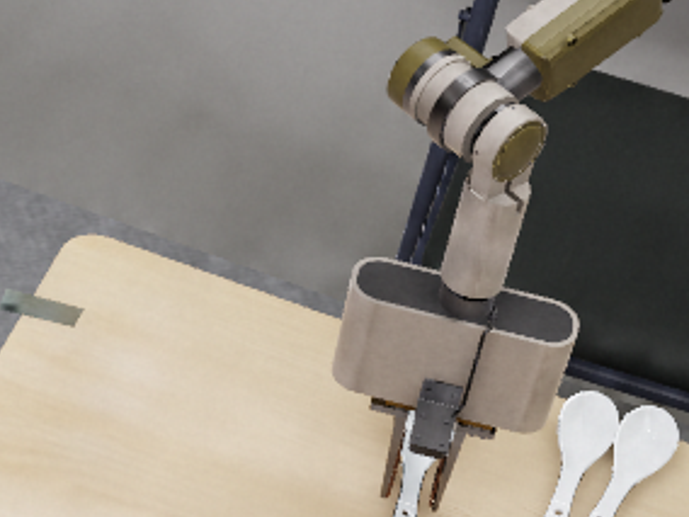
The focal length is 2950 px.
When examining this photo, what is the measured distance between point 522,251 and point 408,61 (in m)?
0.664

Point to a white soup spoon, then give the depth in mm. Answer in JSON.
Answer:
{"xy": [651, 423], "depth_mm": 2155}

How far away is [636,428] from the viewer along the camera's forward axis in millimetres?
2153

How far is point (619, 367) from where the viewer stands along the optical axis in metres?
2.483

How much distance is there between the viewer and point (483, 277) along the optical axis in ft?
6.261

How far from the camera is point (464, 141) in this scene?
73.21 inches

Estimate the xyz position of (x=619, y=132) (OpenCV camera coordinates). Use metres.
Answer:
(0.248, -0.114, 2.665)

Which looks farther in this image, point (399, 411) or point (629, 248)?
point (629, 248)

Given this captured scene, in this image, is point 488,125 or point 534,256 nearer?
point 488,125

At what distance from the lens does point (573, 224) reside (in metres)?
2.562

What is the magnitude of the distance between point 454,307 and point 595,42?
0.639 ft

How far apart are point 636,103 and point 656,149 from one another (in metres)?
0.064

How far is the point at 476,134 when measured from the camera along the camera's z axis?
1.854m

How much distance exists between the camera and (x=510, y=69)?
1.882 metres

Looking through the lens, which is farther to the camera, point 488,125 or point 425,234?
point 425,234

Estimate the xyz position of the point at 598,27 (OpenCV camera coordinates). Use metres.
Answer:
(0.162, -0.148, 1.896)

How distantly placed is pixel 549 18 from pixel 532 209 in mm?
684

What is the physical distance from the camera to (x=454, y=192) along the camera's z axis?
2579mm
